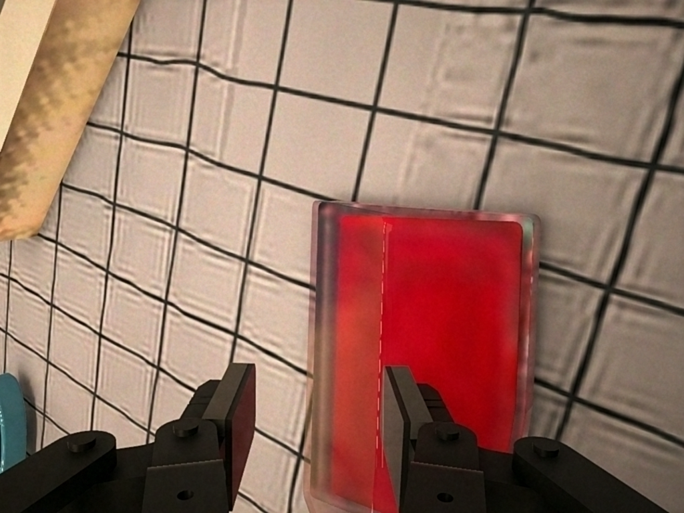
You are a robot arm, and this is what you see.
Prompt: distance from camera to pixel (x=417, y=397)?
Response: ~5.3 in.

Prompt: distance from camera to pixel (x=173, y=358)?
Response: ~11.2 in.

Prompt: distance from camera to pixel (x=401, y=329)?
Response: ~7.9 in.

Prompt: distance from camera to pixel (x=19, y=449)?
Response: ~14.1 in.

